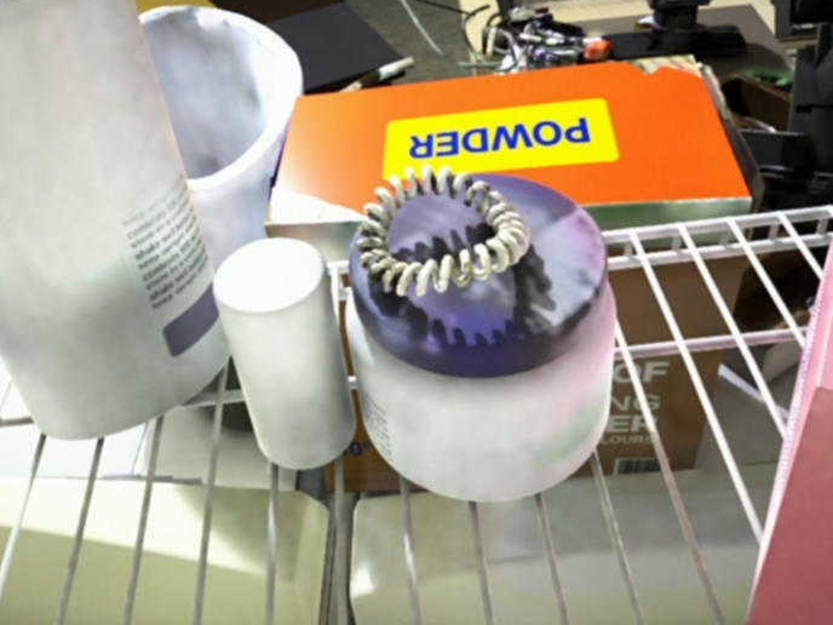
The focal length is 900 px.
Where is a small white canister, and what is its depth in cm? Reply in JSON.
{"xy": [281, 357], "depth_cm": 32.6}
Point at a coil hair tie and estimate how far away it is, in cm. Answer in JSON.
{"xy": [500, 248], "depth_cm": 30.5}
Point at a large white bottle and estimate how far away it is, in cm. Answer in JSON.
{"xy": [50, 51], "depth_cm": 29.2}
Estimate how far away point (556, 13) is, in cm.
154.5
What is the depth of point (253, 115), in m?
0.792
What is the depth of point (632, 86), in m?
0.612
